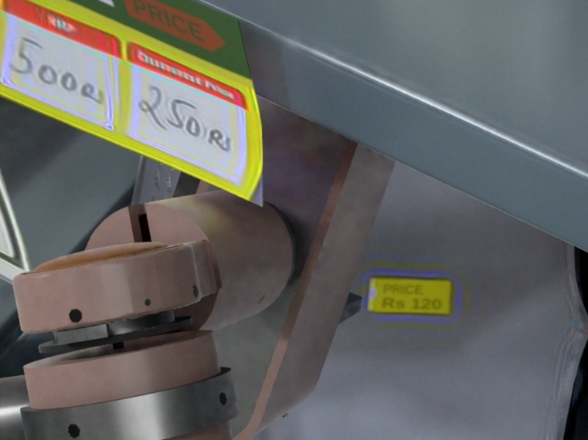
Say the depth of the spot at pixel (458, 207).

991 millimetres

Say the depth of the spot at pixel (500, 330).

940 millimetres

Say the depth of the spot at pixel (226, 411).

527 millimetres

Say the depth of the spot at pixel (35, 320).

522 millimetres

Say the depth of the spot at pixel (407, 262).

971 millimetres

